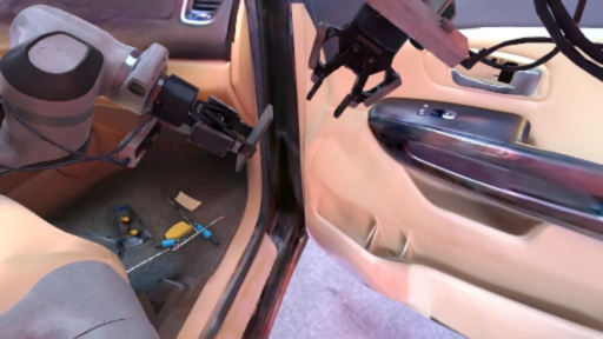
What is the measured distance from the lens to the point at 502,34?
46.3 centimetres

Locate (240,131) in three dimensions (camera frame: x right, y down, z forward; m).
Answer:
(-0.110, -0.069, 0.582)

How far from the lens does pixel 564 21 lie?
159 millimetres

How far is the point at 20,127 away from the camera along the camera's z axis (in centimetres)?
39.4

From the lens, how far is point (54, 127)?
0.400 m

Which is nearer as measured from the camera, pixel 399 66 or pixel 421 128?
pixel 421 128

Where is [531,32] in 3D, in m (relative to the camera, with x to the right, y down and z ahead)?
(0.317, -0.189, 0.441)

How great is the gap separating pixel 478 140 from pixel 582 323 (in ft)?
1.260

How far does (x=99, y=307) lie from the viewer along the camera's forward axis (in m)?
0.322

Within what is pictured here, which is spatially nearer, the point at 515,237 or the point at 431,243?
the point at 515,237

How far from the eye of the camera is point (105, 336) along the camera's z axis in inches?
11.73

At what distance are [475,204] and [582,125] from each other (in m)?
0.188

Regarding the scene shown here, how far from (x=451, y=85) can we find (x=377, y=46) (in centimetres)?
19.9

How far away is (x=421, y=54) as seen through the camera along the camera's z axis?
549 millimetres

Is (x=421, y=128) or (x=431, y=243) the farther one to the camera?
(x=431, y=243)

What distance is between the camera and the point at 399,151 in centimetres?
59.4

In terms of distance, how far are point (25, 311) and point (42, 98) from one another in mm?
224
